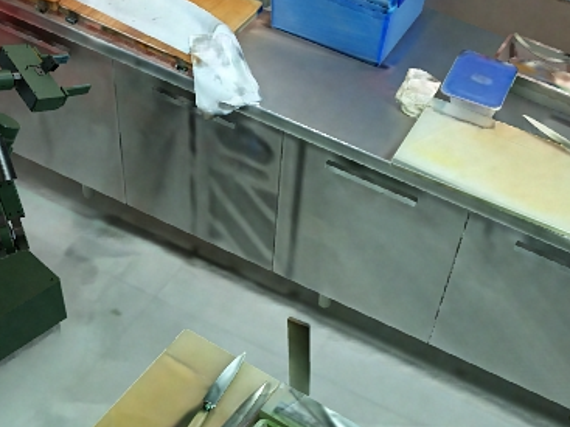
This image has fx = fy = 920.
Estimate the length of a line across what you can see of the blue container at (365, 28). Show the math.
Real size ~ 46.7 cm
Edges: (272, 14), (417, 15)
Apparent size = sqrt((417 - 272)**2 + (15 - 14)**2) = 145 px
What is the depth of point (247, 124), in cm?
272.1
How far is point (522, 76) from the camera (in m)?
2.693
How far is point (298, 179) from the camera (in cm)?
278.3
